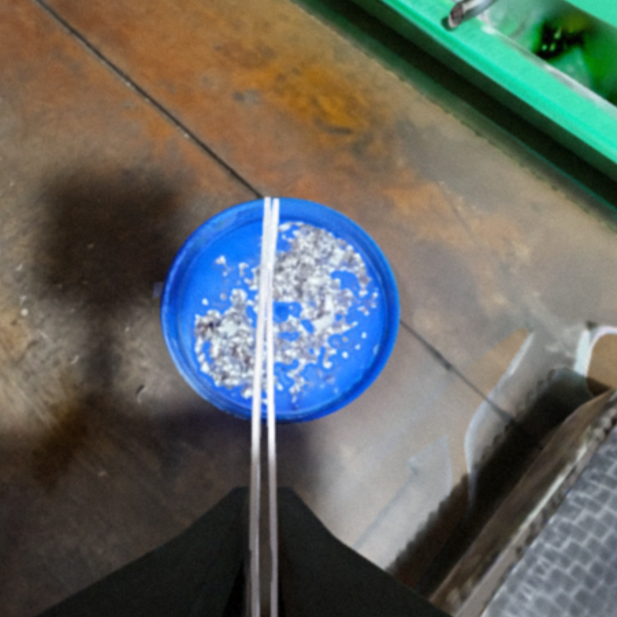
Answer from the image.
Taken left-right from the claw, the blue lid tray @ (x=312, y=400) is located 1.5cm right.
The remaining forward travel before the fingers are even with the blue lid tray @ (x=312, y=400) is 6.5cm.
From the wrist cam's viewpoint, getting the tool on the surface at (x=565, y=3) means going up.
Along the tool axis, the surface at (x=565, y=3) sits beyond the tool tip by 13.0cm.
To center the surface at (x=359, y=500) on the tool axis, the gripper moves 3.0cm right and 3.1cm down.
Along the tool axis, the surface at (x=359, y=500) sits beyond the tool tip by 5.0cm.
